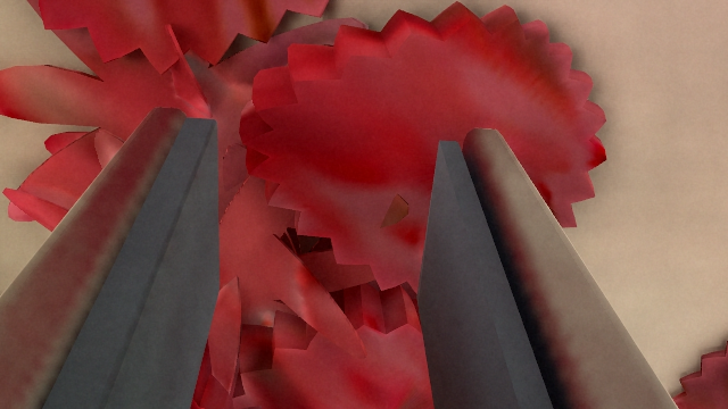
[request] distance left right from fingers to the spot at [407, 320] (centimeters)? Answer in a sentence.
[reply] The sideways correction needed to align the end effector with the spot at [407, 320] is 1.2 cm to the right.
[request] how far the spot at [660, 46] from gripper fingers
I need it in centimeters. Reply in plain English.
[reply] Straight-line range from the fingertips to the spot at [660, 46]: 5.2 cm.
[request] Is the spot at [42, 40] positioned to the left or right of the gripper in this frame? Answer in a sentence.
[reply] The lateral correction needed for the spot at [42, 40] is to the left.
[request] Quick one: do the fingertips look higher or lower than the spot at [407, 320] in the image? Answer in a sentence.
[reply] The fingertips are higher in the image.
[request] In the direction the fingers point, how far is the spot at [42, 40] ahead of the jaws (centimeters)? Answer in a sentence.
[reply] The approach depth from the fingertips to the spot at [42, 40] is about 2.5 cm.
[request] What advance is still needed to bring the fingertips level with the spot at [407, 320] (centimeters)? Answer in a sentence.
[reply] The approach-axis offset between the TCP and the spot at [407, 320] is 2.2 cm.
